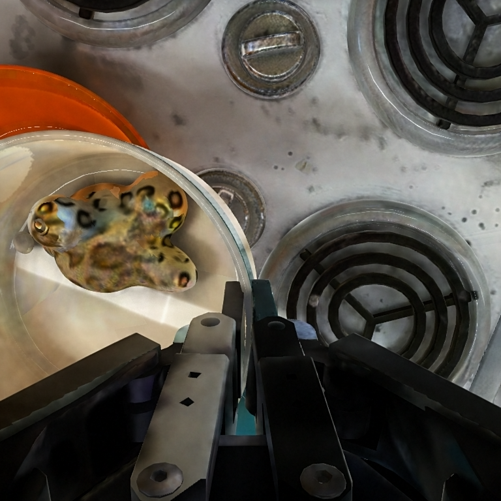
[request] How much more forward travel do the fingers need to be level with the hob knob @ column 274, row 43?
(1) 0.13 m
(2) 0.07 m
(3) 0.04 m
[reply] 1
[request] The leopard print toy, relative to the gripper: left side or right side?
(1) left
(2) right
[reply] 1
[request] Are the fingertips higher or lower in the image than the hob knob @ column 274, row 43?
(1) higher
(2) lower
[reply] 2
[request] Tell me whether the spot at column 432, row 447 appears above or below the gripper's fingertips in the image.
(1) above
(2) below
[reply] 2
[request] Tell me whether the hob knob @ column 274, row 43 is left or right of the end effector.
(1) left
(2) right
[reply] 2
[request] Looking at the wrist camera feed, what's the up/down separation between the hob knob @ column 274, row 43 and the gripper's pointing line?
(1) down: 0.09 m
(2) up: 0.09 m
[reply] 2
